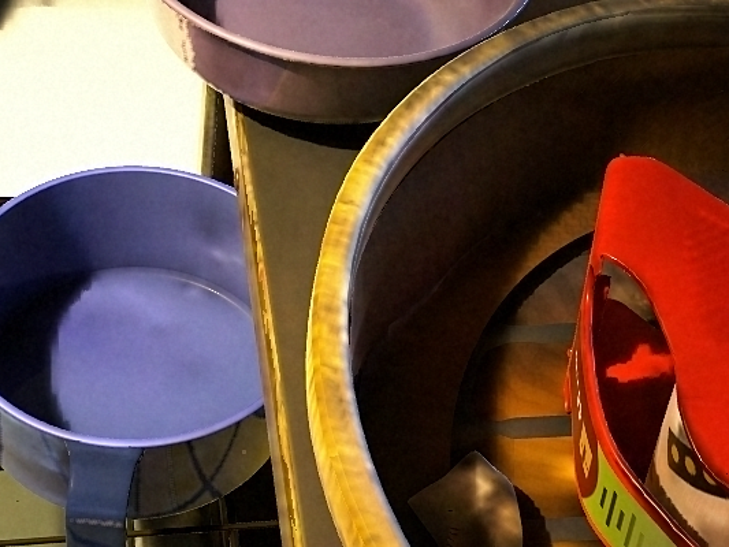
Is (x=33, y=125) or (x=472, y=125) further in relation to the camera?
(x=33, y=125)

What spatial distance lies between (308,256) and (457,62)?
66 millimetres

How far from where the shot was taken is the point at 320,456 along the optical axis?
0.292 metres

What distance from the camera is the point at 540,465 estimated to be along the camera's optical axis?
359mm

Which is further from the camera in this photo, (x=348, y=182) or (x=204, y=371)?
(x=204, y=371)

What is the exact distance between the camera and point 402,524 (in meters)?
0.335

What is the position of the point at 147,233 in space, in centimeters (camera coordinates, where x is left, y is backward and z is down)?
(7.2, -50.5, -1.3)

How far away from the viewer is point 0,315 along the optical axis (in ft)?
1.605

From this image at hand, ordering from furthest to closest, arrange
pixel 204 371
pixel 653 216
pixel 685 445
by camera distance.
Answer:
pixel 204 371, pixel 653 216, pixel 685 445

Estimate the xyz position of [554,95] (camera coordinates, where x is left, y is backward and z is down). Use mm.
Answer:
(-49, -396, -46)

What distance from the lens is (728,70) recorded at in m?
0.409

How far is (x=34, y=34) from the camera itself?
32.45 inches

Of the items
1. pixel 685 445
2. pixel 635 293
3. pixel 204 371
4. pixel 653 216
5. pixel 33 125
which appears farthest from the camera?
pixel 33 125

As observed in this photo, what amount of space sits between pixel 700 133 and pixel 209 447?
162 mm

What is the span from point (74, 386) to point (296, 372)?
13.7 cm

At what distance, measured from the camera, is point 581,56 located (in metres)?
0.389

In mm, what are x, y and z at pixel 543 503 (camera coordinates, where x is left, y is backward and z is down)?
(-41, -352, 53)

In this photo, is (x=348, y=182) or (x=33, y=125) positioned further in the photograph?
(x=33, y=125)

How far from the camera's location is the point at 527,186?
40.8 cm

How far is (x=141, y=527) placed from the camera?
0.548 metres

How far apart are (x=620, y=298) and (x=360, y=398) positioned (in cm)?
8.3

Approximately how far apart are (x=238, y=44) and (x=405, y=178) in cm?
5.8

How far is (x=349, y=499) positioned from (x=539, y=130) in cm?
15.2
